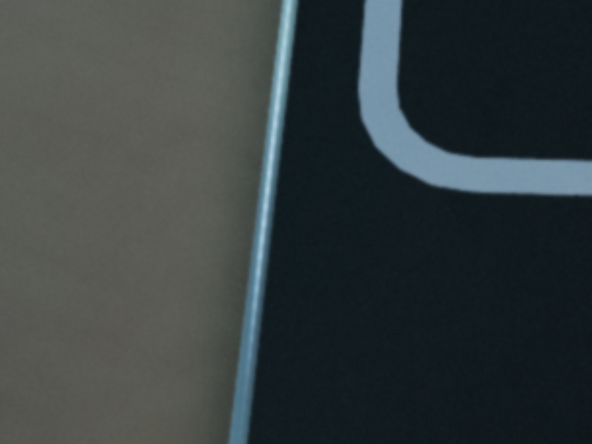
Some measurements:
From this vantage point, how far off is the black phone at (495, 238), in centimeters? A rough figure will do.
15 centimeters

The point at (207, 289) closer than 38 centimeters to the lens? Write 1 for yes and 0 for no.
1

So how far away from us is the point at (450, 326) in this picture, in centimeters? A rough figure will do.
14 centimeters

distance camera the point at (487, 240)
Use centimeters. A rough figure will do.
15 centimeters

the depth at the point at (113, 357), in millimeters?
158 millimeters

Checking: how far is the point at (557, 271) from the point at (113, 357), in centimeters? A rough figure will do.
6 centimeters

